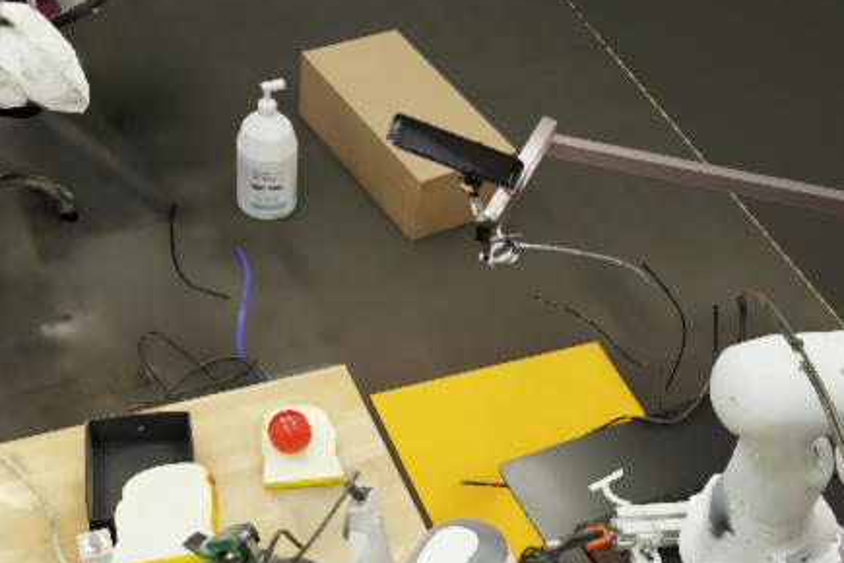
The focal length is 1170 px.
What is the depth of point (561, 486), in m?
1.64
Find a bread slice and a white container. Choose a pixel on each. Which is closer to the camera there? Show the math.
Bread slice: pixel (163, 503), depth: about 121.3 cm
White container: pixel (272, 187), depth: about 292.2 cm
Depths: 121.3 < 292.2
Answer: bread slice
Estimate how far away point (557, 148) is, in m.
1.60
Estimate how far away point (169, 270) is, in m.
2.83
